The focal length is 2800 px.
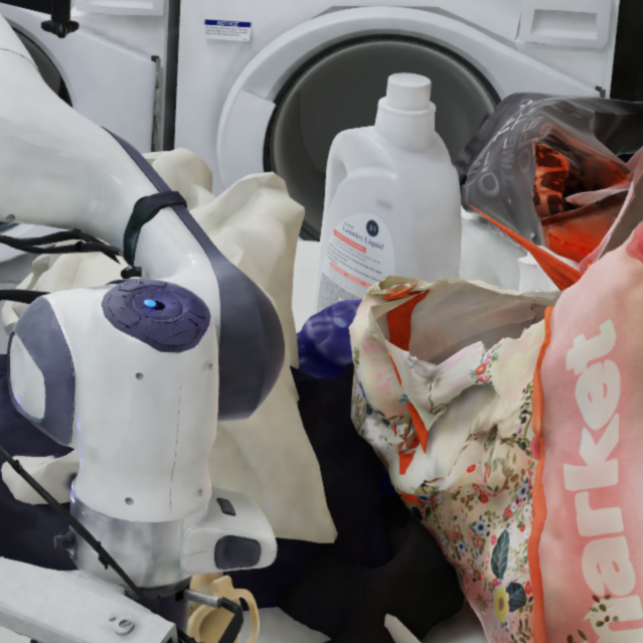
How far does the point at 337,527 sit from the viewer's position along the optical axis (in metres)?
2.349

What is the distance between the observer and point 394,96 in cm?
273.5

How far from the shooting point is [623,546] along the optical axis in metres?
2.190

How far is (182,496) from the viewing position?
1.755 meters

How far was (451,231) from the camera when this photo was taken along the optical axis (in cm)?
275.3

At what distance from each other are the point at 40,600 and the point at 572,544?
23.44 inches

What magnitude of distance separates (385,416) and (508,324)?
0.696 ft

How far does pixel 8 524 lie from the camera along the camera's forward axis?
2380 mm

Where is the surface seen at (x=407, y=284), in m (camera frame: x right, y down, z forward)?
(0.072, -0.032, 2.368)

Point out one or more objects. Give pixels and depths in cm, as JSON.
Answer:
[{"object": "black cloth", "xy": [379, 543], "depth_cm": 234.5}]

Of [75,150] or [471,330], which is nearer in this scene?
[75,150]

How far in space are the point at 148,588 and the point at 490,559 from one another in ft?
1.840

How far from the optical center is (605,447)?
7.245ft

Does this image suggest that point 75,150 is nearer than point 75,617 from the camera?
No

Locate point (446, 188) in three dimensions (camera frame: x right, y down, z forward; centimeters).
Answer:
(12.3, -13.1, 275.0)

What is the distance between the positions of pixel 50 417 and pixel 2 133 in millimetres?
245

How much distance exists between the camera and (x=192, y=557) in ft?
5.821

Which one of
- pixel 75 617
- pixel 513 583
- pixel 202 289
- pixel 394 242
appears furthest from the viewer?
pixel 394 242
